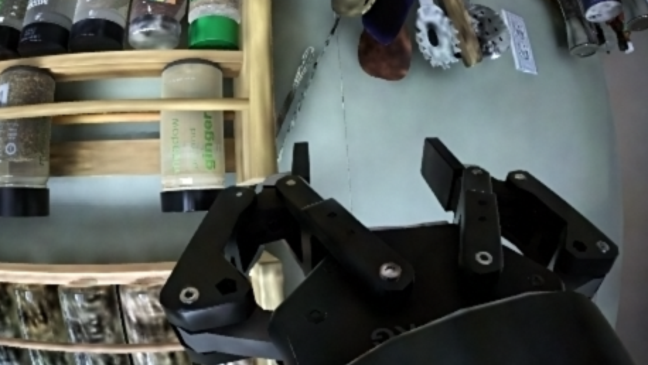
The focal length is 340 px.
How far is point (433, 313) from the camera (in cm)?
7.0
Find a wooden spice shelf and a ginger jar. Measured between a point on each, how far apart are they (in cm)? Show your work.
Wooden spice shelf: at (255, 40), depth ≈ 21.2 cm
Ginger jar: at (193, 136), depth ≈ 21.0 cm
Difference in the image plane ≈ 7.6 cm
Depth difference = 21.2 - 21.0 = 0.2 cm
Straight-line distance = sqrt(difference in the image plane^2 + depth difference^2) = sqrt(7.6^2 + 0.2^2) = 7.6 cm
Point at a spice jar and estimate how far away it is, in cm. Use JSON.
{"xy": [20, 152], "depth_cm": 16.7}
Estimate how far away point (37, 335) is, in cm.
16.6
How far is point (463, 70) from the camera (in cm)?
41.2
